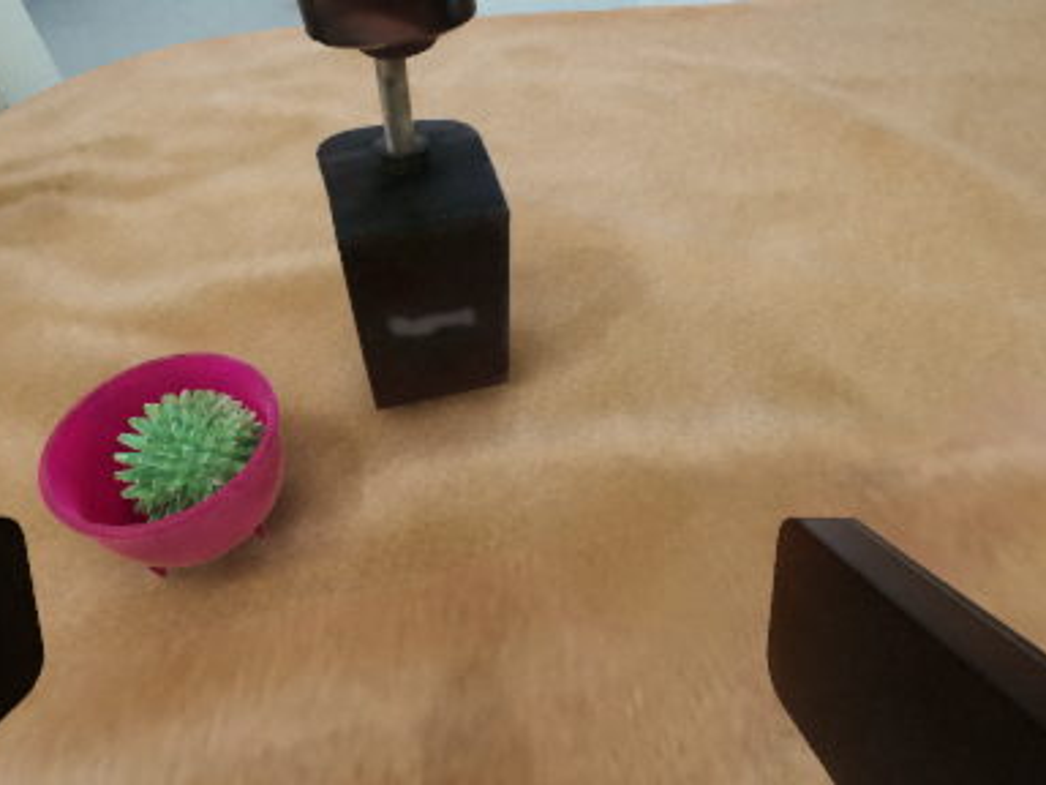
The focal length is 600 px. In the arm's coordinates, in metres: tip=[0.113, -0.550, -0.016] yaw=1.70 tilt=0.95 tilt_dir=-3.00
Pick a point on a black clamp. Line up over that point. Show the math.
Black clamp: at (404, 273)
Spot straight below the gripper: (456, 704)
Gap right in the picture ≈ -0.013 m
Gap up in the picture ≈ 0.094 m
Picture right, in the arm's axes = (cos(yaw), sin(yaw)) = (cos(1.70), sin(1.70)) = (-0.129, 0.992)
Picture up, in the arm's axes = (-sin(yaw), cos(yaw)) = (-0.992, -0.129)
Move = gap right × picture right + gap up × picture up = -0.013 × (-0.129, 0.992) + 0.094 × (-0.992, -0.129) = (-0.092, -0.025) m
Goal = tip + move = (0.113, -0.550) + (-0.092, -0.025) = (0.021, -0.575) m
Length of the move = √((-0.092)² + (-0.025)²) = 0.095 m
Lined up to begin with (within 0.02 m)? 0.095 ≥ 0.02, so no
